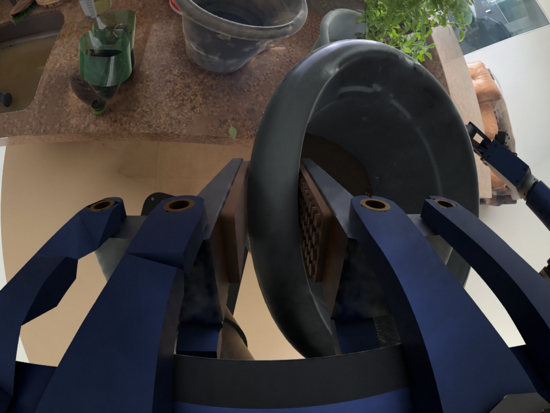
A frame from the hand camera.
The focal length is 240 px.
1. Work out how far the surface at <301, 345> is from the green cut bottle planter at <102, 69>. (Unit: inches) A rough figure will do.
About 17 inches apart.
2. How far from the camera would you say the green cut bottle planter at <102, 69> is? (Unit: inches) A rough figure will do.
About 11 inches from the camera.
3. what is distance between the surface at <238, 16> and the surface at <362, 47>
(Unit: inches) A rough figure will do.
About 22 inches apart.
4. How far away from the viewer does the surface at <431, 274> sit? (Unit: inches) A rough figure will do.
About 1 inch.
